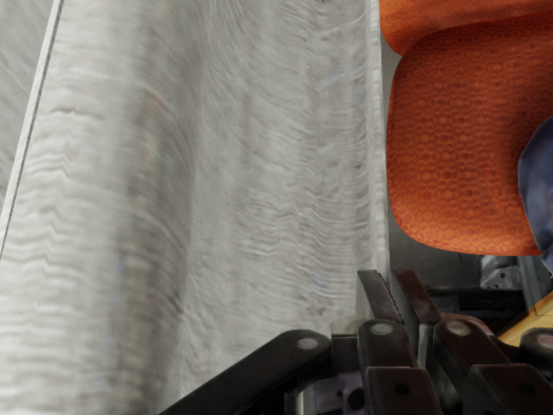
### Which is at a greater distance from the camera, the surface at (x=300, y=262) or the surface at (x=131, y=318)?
the surface at (x=300, y=262)

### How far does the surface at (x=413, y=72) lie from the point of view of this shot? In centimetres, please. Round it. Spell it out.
ninety centimetres

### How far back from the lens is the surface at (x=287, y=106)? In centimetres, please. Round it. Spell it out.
twenty-eight centimetres

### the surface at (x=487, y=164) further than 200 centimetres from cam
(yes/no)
no

